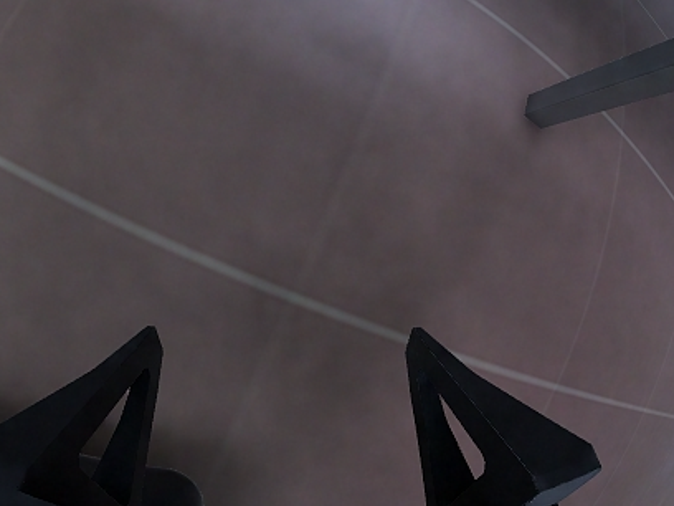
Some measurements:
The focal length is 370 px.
hand lateral shift for the metal stand near (587, 88) = 22.6 cm right
gripper approach distance the metal stand near (587, 88) = 14.2 cm
TCP advance needed to reach the spot at pixel (322, 285) = 11.0 cm
